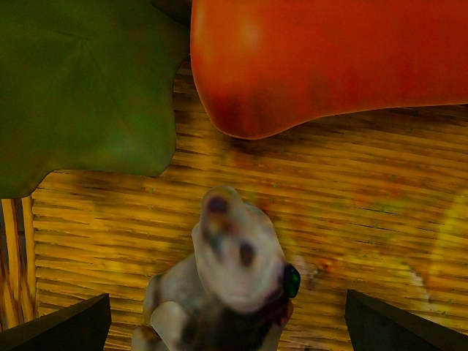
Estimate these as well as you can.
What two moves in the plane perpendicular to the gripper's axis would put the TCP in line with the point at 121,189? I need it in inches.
1.3 inches to the left, 1.3 inches up
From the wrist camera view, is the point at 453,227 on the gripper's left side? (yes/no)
No
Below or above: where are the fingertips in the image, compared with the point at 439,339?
Above
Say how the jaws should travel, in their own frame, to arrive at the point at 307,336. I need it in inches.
1.1 inches to the right, 1.0 inches down, 0.7 inches forward
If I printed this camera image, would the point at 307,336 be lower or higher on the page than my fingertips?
Lower
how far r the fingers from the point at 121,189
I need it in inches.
~1.9 inches
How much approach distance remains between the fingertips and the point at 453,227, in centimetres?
~1.1 centimetres
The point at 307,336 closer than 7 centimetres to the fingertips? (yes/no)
Yes
